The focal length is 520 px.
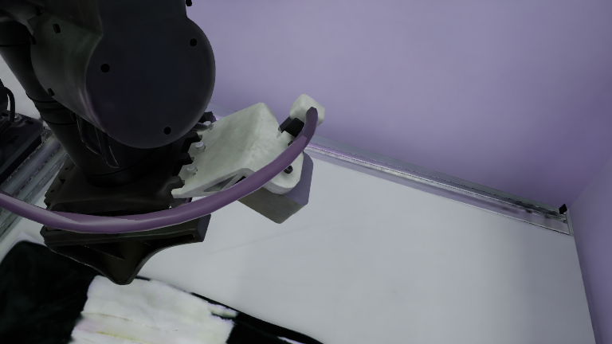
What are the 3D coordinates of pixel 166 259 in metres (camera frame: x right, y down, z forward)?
(-0.161, 0.101, 0.606)

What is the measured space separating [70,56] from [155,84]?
0.03m

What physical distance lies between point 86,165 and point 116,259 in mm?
93

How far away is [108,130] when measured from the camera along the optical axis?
0.20 meters

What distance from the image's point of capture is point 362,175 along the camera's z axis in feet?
2.55

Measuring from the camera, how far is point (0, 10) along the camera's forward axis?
237mm

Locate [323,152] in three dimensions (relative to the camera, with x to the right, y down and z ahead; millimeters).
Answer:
(28, -31, 824)

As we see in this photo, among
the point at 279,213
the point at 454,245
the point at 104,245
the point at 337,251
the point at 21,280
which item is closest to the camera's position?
the point at 279,213

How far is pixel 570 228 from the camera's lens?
801mm

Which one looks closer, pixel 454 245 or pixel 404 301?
pixel 404 301

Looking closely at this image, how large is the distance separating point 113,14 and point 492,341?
22.72 inches

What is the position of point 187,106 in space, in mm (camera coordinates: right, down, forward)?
(-51, -28, 223)

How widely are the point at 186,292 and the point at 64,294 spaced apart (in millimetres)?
124

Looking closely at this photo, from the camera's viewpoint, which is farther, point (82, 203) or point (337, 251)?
point (337, 251)

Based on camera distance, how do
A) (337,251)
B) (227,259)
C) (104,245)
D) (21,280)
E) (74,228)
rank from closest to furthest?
(74,228)
(104,245)
(21,280)
(227,259)
(337,251)

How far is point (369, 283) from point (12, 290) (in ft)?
1.28

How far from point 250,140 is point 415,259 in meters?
0.46

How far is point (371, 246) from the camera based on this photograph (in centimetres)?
68.3

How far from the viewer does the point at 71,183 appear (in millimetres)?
310

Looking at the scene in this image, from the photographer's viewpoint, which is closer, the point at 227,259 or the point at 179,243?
the point at 179,243

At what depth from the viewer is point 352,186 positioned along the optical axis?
756 mm

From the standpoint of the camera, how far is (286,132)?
302mm

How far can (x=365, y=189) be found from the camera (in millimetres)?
758
